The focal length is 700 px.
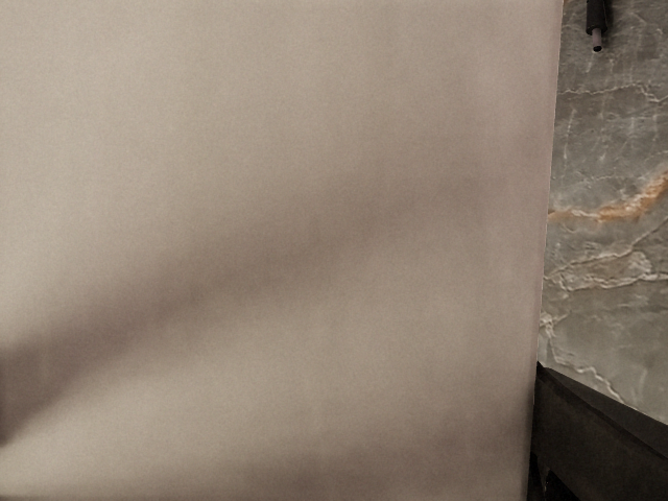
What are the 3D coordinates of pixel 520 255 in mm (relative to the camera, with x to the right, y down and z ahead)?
(23, 1, 85)

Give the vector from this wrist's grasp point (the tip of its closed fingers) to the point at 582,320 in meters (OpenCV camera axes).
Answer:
(0.108, 0.006, 0.181)

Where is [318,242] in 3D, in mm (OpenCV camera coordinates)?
(-2, -1, 84)

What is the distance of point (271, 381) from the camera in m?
0.087

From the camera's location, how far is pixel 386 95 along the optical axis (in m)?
0.081

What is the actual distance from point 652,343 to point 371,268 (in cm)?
20.4

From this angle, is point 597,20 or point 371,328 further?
point 597,20

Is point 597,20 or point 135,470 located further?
point 597,20

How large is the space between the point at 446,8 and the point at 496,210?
0.079ft

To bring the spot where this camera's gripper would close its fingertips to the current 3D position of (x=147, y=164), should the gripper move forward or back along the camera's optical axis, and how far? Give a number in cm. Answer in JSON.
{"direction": "back", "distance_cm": 1.8}

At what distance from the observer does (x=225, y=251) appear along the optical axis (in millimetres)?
84

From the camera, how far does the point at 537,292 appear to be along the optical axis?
0.086 meters

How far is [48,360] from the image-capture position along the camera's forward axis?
0.280ft

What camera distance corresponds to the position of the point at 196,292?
8.4cm

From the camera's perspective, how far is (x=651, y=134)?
0.881 ft

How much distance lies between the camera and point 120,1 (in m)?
0.079

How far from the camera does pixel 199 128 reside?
8.1cm

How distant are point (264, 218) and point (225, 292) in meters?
0.010

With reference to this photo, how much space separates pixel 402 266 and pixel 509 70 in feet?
0.085

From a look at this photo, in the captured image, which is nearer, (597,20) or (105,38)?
(105,38)

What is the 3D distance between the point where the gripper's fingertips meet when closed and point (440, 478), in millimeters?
26

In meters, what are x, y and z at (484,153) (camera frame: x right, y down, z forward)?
(0.018, -0.011, 0.083)

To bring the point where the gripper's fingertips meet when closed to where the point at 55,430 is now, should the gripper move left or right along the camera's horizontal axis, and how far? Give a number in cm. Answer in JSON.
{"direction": "left", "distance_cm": 2.5}

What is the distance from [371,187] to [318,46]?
17mm

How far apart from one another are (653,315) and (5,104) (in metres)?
0.236
